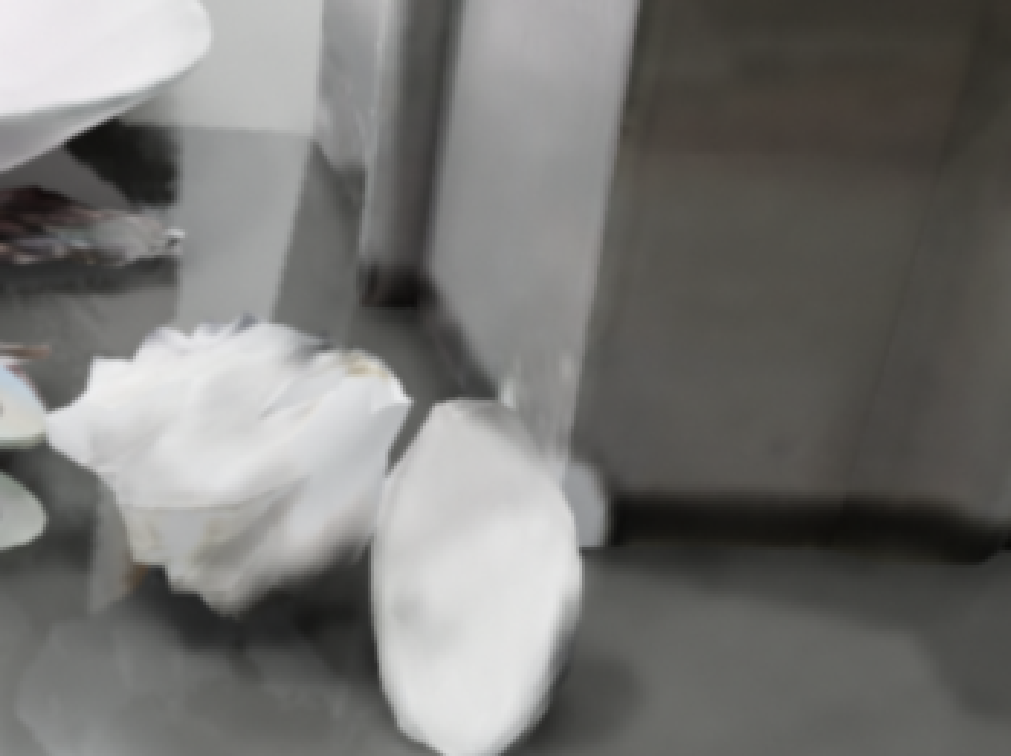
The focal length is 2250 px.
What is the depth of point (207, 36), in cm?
55.0
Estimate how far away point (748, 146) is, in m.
0.39
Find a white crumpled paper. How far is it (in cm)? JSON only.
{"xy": [192, 473], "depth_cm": 35.4}
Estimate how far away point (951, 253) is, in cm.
40.8
